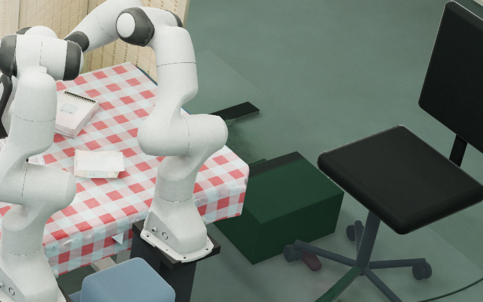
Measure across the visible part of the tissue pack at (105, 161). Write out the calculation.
Physical span ≈ 13.7 cm
Opposite edges: (78, 163), (123, 161)
Span in pixels = √((123 − 78)² + (163 − 161)²) = 45 px
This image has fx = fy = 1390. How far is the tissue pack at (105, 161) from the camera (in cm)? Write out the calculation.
Depth = focal length × physical span / span in pixels = 1390 × 13.7 / 45 = 423.2 cm
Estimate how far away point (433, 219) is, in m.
4.741
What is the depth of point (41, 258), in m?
3.665
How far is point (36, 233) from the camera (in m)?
3.596
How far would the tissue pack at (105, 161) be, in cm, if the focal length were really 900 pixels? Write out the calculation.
Depth = focal length × physical span / span in pixels = 900 × 13.7 / 45 = 274.0 cm
